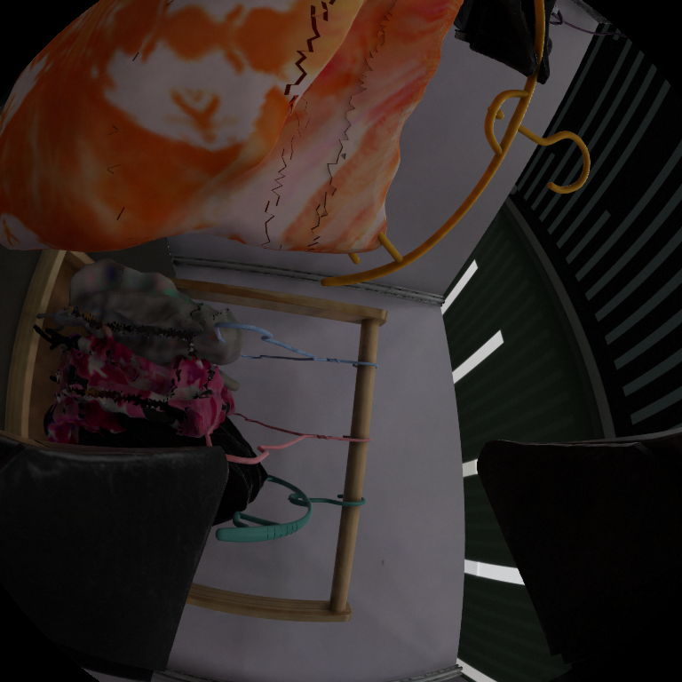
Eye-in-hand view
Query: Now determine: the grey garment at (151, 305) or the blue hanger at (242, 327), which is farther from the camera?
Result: the grey garment
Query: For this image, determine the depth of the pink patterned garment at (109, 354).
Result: 292 millimetres
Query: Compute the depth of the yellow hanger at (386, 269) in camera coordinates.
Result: 244 millimetres
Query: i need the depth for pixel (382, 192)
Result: 189 millimetres
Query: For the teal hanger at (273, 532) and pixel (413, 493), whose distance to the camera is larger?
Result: pixel (413, 493)
